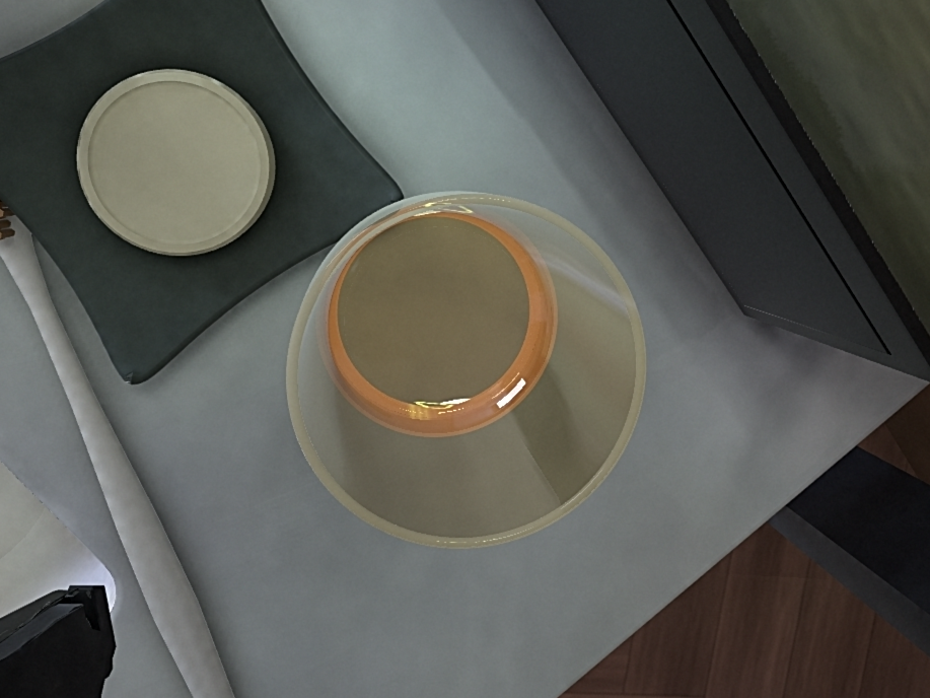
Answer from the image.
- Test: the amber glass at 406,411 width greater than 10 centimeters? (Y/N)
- N
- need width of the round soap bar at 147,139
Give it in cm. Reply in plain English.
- From the image, the width of the round soap bar at 147,139 is estimated at 4.4 centimeters.
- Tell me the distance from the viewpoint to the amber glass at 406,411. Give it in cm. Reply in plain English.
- The z-distance from the camera to the amber glass at 406,411 is 23.7 centimeters.
